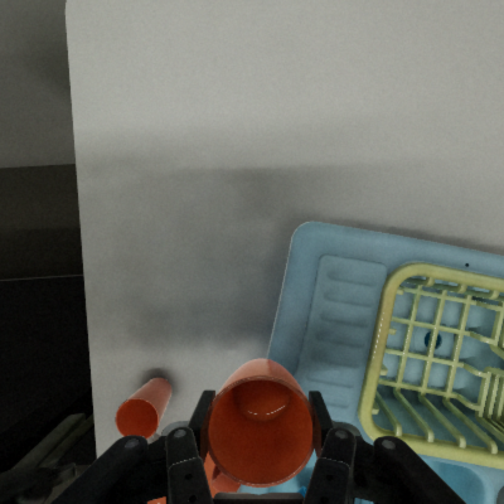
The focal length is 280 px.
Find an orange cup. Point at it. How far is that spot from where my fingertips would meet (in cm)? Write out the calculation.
Where the fingertips would meet: pixel (261, 402), depth ≈ 16.8 cm
Orange cup: pixel (269, 441), depth ≈ 16.8 cm
Forward = object depth − fingertip depth = 16.8 − 16.8 = 0.0 cm
Right of the fingertips ≈ 0.5 cm
Down from the fingertips ≈ 2.4 cm
Straight-line distance = √(forward² + right² + down²) = √(0.0² + 0.5² + 2.4²) = 2.5 cm
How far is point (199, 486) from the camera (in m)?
0.09
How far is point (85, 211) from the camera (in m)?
0.31
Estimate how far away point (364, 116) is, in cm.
30.9
